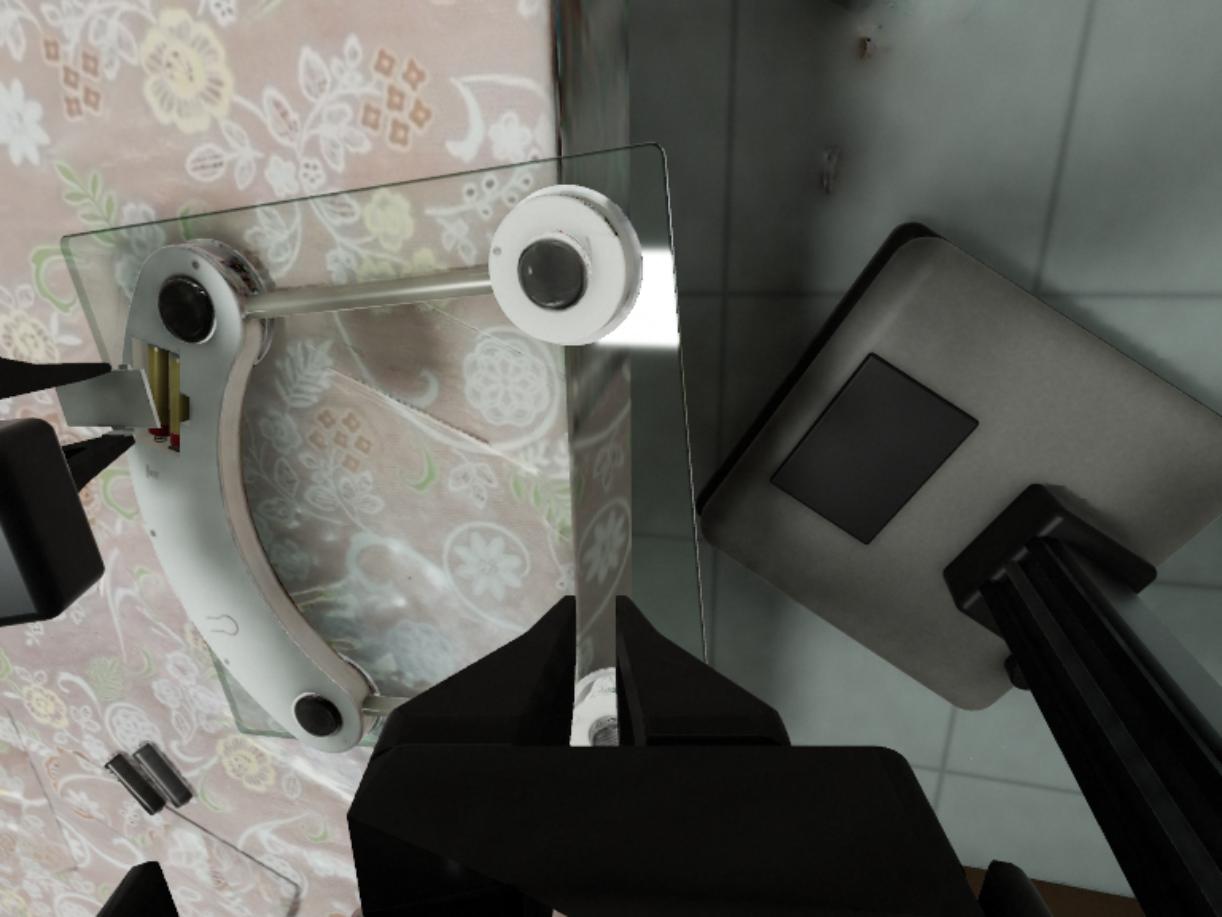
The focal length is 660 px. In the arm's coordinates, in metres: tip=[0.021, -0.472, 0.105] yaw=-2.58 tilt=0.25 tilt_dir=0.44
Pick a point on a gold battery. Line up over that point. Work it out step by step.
Gold battery: at (174, 378)
Where the gripper would land: (661, 479)
Offset right in the picture ≈ -0.208 m
Offset up in the picture ≈ 0.029 m
Picture right, in the arm's axes = (cos(yaw), sin(yaw)) = (cos(-2.58), sin(-2.58)) = (-0.846, -0.533)
Picture up, in the arm's axes = (-sin(yaw), cos(yaw)) = (0.533, -0.846)
Move = offset right × picture right + offset up × picture up = -0.208 × (-0.846, -0.533) + 0.029 × (0.533, -0.846) = (0.191, 0.086) m
Target = tip + move = (0.021, -0.472) + (0.191, 0.086) = (0.212, -0.386) m
Length of the move = √(0.191² + 0.086²) = 0.209 m
Lined up before the move (within 0.02 m)? 0.209 ≥ 0.02, so no
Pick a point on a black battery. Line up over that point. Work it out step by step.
Black battery: at (153, 803)
Where the gripper would land: (661, 479)
Offset right in the picture ≈ -0.311 m
Offset up in the picture ≈ -0.248 m
Picture right, in the arm's axes = (cos(yaw), sin(yaw)) = (cos(-2.58), sin(-2.58)) = (-0.846, -0.533)
Picture up, in the arm's axes = (-sin(yaw), cos(yaw)) = (0.533, -0.846)
Move = offset right × picture right + offset up × picture up = -0.311 × (-0.846, -0.533) + (-0.248) × (0.533, -0.846) = (0.131, 0.376) m
Target = tip + move = (0.021, -0.472) + (0.131, 0.376) = (0.152, -0.096) m
Length of the move = √(0.131² + 0.376²) = 0.398 m
Lined up before the move (within 0.02 m)? 0.398 ≥ 0.02, so no
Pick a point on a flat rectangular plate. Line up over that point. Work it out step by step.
Flat rectangular plate: at (123, 411)
Where the gripper would land: (661, 479)
Offset right in the picture ≈ -0.207 m
Offset up in the picture ≈ 0.022 m
Picture right, in the arm's axes = (cos(yaw), sin(yaw)) = (cos(-2.58), sin(-2.58)) = (-0.846, -0.533)
Picture up, in the arm's axes = (-sin(yaw), cos(yaw)) = (0.533, -0.846)
Move = offset right × picture right + offset up × picture up = -0.207 × (-0.846, -0.533) + 0.022 × (0.533, -0.846) = (0.187, 0.092) m
Target = tip + move = (0.021, -0.472) + (0.187, 0.092) = (0.208, -0.380) m
Length of the move = √(0.187² + 0.092²) = 0.208 m
Lined up before the move (within 0.02 m)? 0.208 ≥ 0.02, so no
